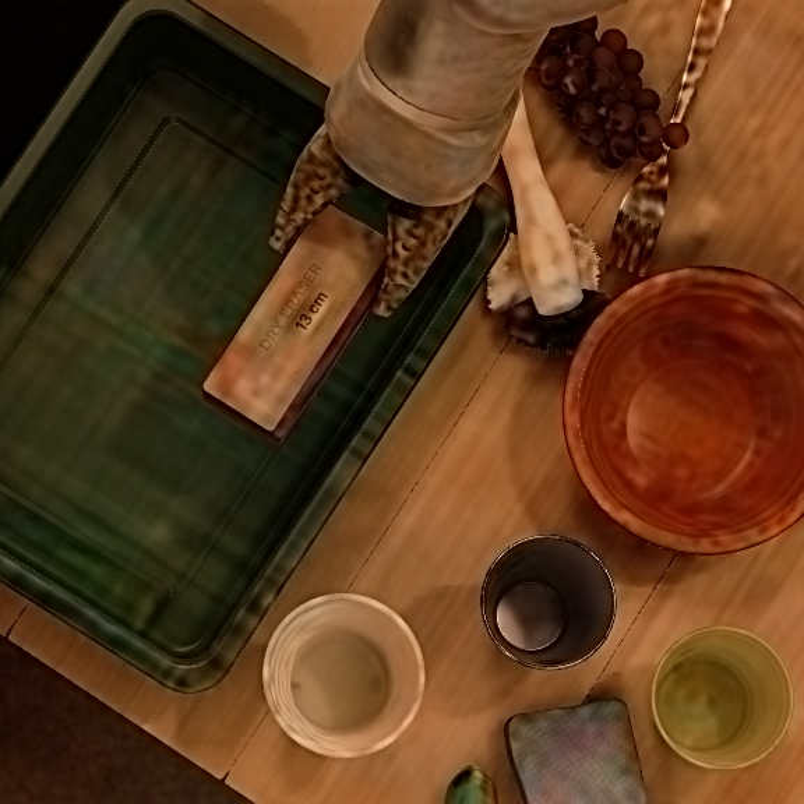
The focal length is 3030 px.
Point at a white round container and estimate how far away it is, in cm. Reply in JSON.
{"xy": [373, 683], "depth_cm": 177.4}
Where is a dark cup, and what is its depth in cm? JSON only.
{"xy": [550, 613], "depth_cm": 178.2}
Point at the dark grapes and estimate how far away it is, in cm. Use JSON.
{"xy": [596, 98], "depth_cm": 179.4}
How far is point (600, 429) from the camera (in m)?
1.78
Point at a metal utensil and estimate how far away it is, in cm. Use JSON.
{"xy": [653, 179], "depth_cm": 181.8}
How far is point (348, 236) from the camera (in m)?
1.69
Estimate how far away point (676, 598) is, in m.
1.79
